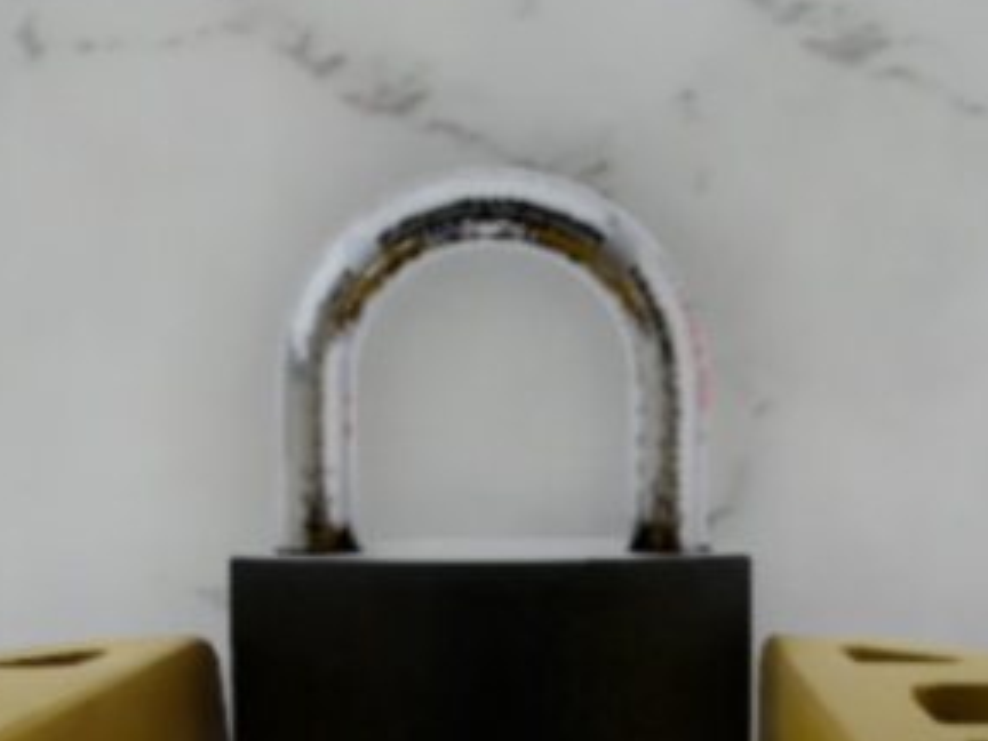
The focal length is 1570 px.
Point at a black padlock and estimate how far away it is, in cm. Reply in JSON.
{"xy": [557, 739], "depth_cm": 9.3}
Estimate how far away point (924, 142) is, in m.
0.14
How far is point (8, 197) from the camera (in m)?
0.14
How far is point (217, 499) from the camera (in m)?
0.14
